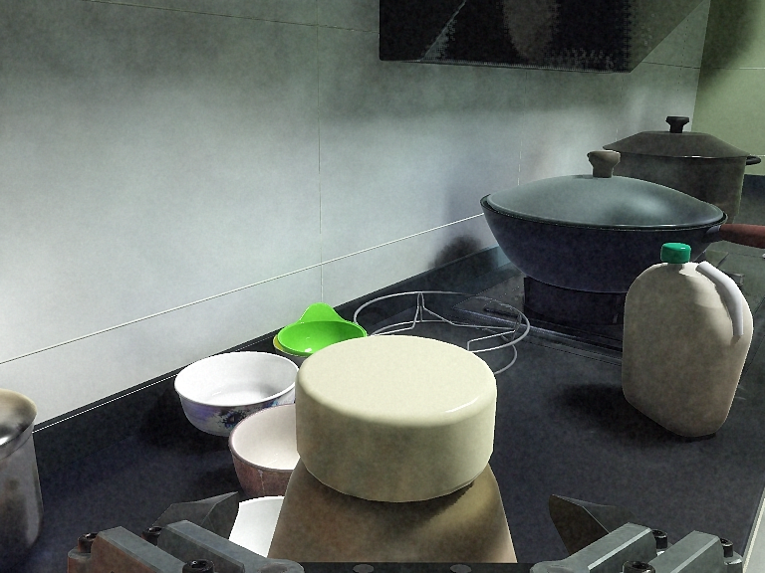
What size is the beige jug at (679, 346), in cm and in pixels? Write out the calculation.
True span ≈ 18.1 cm
Edges: (656, 421), (706, 261)
Apparent span = √((706 - 656)² + (421 - 261)²) = 168 px
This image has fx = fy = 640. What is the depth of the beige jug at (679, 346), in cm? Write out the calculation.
Distance = focal length · true span / apparent span = 640 · 18.1 / 168 = 69.0 cm
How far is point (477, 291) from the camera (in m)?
1.14
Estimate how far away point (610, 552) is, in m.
0.13
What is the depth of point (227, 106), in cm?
69.6
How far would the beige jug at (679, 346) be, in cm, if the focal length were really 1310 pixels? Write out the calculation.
Distance = focal length · true span / apparent span = 1310 · 18.1 / 168 = 141.1 cm
